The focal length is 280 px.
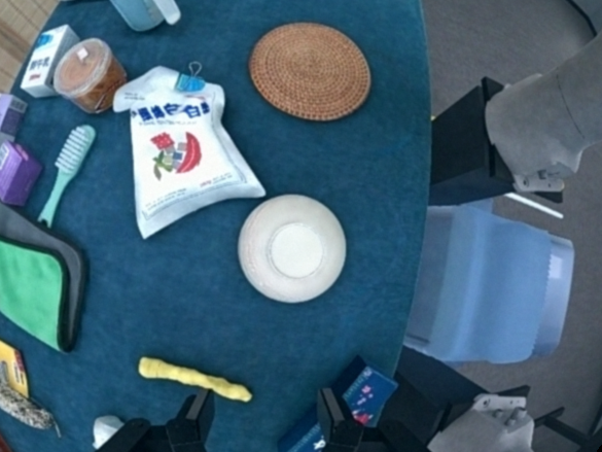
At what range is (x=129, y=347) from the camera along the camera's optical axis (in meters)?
0.275

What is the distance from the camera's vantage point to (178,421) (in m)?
0.099

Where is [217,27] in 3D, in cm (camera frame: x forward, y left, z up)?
(30.8, 10.9, 27.5)

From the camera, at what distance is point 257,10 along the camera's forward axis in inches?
12.47

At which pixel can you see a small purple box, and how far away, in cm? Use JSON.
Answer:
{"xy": [16, 187], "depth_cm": 23.1}

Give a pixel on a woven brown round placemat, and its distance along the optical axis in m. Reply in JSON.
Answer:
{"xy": [332, 81], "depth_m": 0.315}

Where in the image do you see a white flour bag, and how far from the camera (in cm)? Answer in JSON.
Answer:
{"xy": [175, 185], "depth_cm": 25.6}

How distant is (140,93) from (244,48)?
0.489 feet

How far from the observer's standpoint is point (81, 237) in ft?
0.897

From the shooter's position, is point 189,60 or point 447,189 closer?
point 189,60

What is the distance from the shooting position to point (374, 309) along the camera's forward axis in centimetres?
31.4

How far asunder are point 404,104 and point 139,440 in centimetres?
41.1

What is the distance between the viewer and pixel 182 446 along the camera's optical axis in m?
0.079

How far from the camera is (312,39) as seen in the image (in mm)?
316

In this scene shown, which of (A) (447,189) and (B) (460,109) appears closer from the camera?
(B) (460,109)

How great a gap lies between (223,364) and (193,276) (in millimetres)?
110

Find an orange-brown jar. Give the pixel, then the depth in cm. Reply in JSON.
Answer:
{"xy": [103, 94], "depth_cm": 25.4}

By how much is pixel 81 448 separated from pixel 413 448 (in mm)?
497

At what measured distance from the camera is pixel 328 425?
4.60 inches

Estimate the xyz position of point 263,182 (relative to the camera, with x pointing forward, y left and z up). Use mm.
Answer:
(305, 41, 48)
